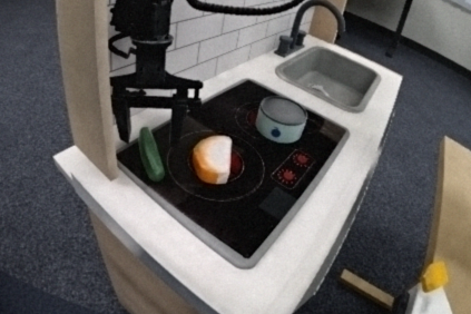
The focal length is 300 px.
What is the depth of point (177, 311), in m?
0.348
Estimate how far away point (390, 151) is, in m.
1.287
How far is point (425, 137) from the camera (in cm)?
144.3
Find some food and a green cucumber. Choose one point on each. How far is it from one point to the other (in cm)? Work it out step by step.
Food: at (212, 167), depth ≈ 29.8 cm
Green cucumber: at (156, 168), depth ≈ 29.0 cm
Difference in the image plane ≈ 5.4 cm
Depth difference = 29.8 - 29.0 = 0.8 cm
Total distance = √(difference in the image plane² + depth difference²) = √(5.4² + 0.8²) = 5.5 cm
